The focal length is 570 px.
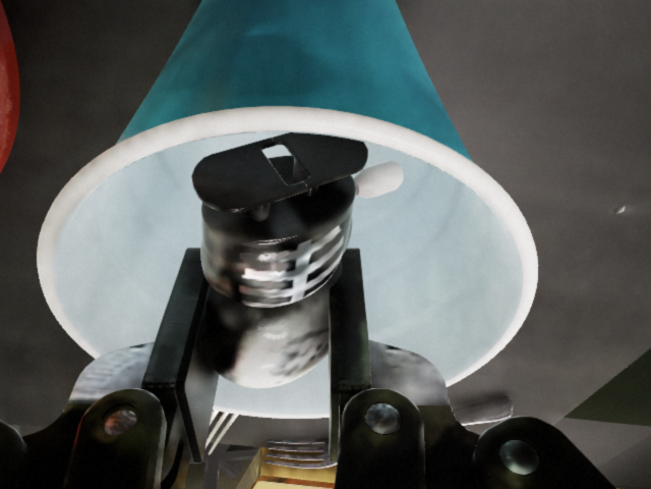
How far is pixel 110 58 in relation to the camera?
201 mm

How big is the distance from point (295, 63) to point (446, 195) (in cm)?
6.1

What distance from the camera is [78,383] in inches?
3.67

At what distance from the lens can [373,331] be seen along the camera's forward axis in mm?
154

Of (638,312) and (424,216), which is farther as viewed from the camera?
(638,312)

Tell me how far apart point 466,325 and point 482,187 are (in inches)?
2.08

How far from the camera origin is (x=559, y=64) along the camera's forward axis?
20.4cm

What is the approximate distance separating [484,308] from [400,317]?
0.03m

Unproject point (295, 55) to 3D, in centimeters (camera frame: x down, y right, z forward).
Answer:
(-3.3, -0.5, 10.1)

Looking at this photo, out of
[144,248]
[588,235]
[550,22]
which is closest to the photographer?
[144,248]

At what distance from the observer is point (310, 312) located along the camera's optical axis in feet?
0.34

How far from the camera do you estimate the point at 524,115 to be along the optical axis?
221mm

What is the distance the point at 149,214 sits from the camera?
145 millimetres

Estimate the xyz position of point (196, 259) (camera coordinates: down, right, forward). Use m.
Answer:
(0.003, -0.026, 0.114)

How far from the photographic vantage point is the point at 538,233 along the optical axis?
0.27m

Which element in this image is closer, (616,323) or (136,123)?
(136,123)

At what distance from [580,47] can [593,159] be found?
0.181ft

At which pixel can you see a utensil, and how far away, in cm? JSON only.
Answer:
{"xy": [497, 408], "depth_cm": 38.6}
